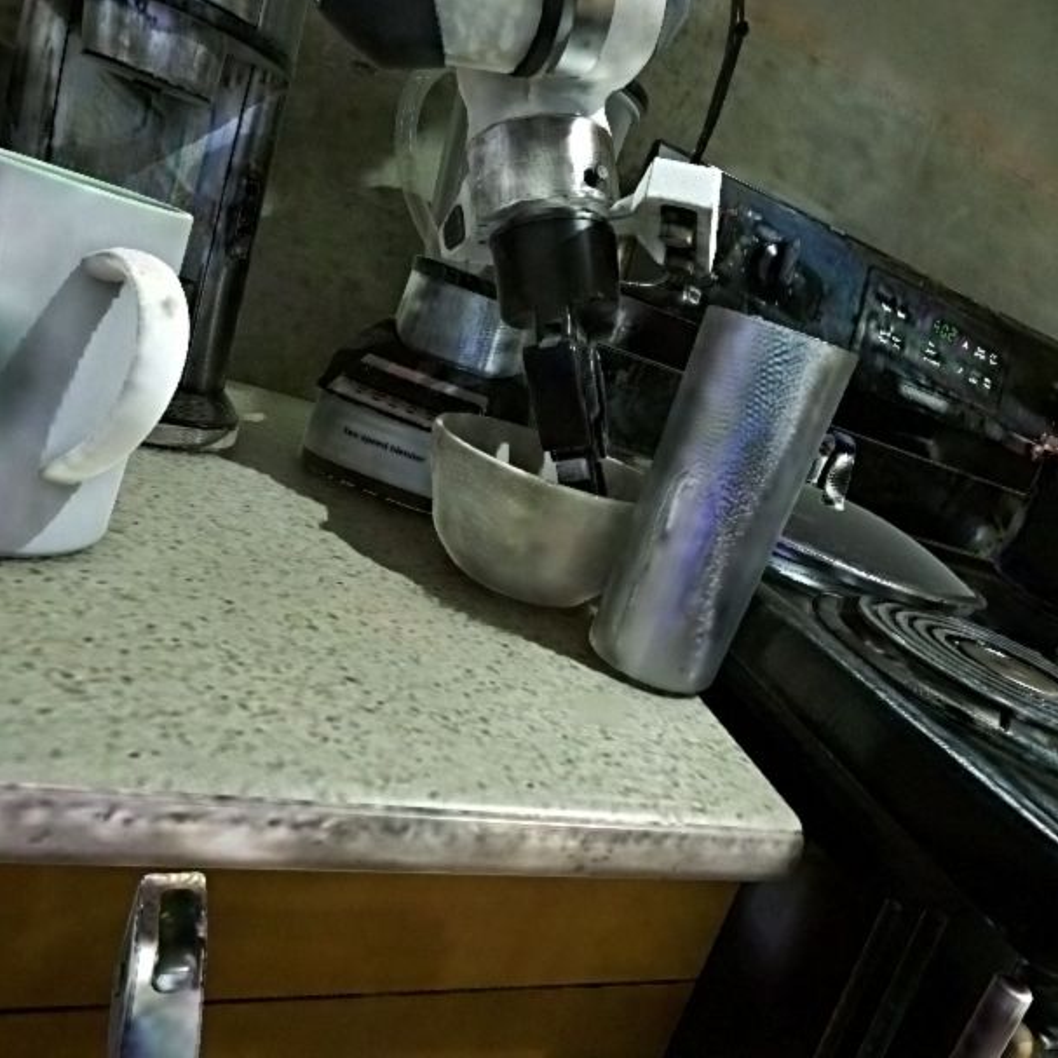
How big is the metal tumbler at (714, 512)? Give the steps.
Real size ≈ 18.7 cm
Endpoints: (650, 684), (784, 327)
Size in the image = √((784 − 650)² + (684 − 327)²) = 381 px
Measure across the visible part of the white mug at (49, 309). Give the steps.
Real size ≈ 15.1 cm
Endpoints: (18, 557), (67, 169)
Size in the image = √((67 − 18)² + (557 − 169)²) = 391 px
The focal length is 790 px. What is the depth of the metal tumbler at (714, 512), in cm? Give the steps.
Distance = focal length × real size ÷ size in the image = 790 × 18.7 ÷ 381 = 38.8 cm
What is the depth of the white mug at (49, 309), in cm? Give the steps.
Distance = focal length × real size ÷ size in the image = 790 × 15.1 ÷ 391 = 30.5 cm
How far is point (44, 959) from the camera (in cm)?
26.7
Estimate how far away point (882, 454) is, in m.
0.894
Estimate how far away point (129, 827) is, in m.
0.225
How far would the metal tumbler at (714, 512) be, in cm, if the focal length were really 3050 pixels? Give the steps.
Distance = focal length × real size ÷ size in the image = 3050 × 18.7 ÷ 381 = 149.7 cm
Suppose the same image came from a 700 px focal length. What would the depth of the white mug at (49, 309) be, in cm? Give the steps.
Distance = focal length × real size ÷ size in the image = 700 × 15.1 ÷ 391 = 27.0 cm
